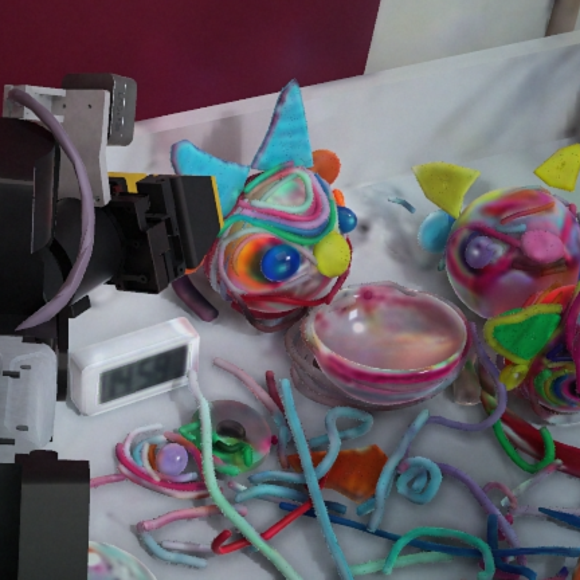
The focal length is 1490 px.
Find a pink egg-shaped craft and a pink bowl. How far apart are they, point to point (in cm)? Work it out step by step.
Pink egg-shaped craft: at (488, 236), depth: about 104.3 cm
Pink bowl: at (415, 332), depth: about 103.6 cm
Gap in the image plane: about 8.5 cm
Depth gap = 104.3 - 103.6 = 0.7 cm
Distance = sqrt(gap in the image plane^2 + depth gap^2) = sqrt(8.5^2 + 0.7^2) = 8.5 cm
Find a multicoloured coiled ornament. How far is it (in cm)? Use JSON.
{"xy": [134, 470], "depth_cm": 95.4}
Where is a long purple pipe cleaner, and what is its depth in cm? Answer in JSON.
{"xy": [473, 428], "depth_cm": 98.6}
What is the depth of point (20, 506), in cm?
55.8
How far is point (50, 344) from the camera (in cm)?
74.7
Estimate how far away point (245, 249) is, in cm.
100.3
